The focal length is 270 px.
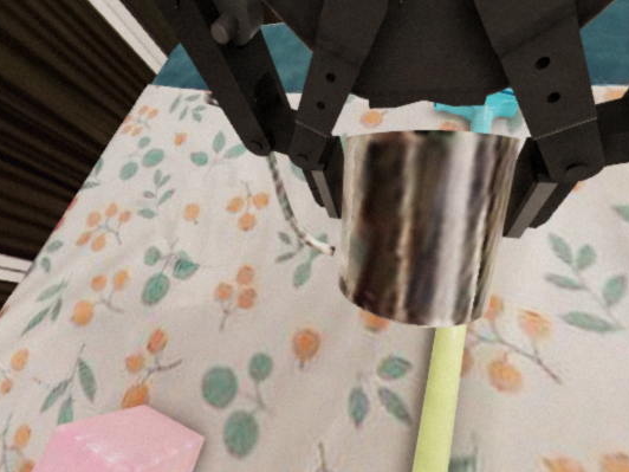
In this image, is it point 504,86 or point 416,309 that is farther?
point 416,309

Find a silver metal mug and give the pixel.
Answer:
[448,246]

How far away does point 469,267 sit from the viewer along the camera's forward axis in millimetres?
96

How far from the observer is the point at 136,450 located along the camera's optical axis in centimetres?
19.0

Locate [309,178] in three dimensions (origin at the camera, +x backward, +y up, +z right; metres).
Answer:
(-0.121, 0.027, -0.001)

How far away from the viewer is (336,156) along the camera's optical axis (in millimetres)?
117

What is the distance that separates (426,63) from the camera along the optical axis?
62 mm

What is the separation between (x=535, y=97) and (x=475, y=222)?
46mm

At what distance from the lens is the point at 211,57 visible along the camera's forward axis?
7.9 centimetres

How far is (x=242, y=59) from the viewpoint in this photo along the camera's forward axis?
8.5 centimetres

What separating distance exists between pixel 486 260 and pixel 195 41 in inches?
4.78

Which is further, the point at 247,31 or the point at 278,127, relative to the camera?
the point at 278,127

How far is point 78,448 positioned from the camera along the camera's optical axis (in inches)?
7.23

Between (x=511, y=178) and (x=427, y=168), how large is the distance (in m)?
0.038

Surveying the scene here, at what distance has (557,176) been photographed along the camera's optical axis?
0.075 metres

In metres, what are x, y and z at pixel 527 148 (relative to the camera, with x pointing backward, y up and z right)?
(-0.088, 0.031, 0.076)

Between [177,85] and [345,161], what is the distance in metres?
0.444

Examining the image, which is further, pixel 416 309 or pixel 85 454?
pixel 85 454
